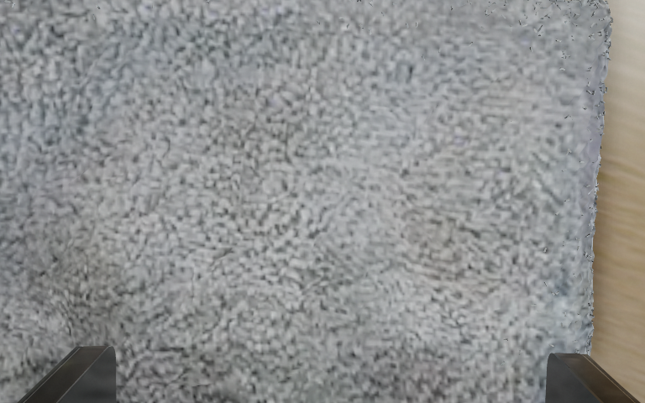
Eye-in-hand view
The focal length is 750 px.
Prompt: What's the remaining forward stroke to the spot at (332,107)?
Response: about 32 mm

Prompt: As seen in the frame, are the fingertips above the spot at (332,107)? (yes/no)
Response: no

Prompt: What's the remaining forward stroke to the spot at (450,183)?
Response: about 32 mm

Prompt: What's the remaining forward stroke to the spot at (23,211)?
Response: about 34 mm

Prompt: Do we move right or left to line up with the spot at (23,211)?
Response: left

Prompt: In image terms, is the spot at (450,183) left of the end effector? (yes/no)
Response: no

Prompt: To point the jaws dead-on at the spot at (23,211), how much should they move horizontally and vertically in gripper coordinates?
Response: left: 79 mm, then up: 31 mm

